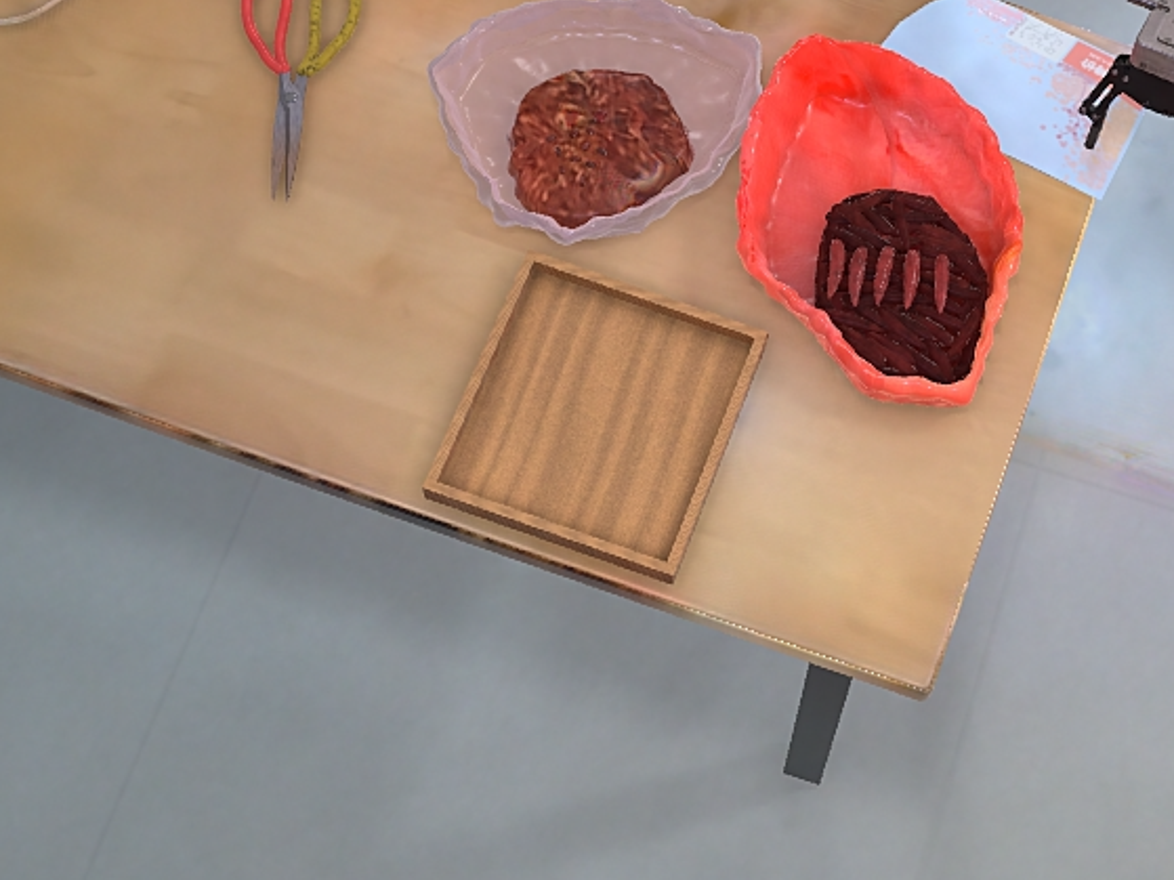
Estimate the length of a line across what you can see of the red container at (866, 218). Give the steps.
Actual size: about 22.9 cm
Opposite edges: (741, 177), (1016, 268)
Size in the image = sqrt((1016 - 741)^2 + (268 - 177)^2) = 290 px
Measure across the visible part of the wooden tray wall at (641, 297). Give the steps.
Actual size: about 20.1 cm
Opposite edges: (525, 257), (766, 341)
Size in the image = sqrt((766 - 525)^2 + (341 - 257)^2) = 255 px
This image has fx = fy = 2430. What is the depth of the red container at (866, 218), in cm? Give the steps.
Distance from the camera = focal length * actual size / size in the image = 2430 * 22.9 / 290 = 191.9 cm
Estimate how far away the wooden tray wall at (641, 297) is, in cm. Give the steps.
Distance from the camera = focal length * actual size / size in the image = 2430 * 20.1 / 255 = 191.5 cm
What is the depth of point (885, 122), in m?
2.015
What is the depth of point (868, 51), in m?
1.981
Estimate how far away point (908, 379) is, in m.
1.877
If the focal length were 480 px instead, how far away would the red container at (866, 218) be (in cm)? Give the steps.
Distance from the camera = focal length * actual size / size in the image = 480 * 22.9 / 290 = 37.9 cm
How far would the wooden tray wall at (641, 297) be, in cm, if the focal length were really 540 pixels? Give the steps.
Distance from the camera = focal length * actual size / size in the image = 540 * 20.1 / 255 = 42.6 cm
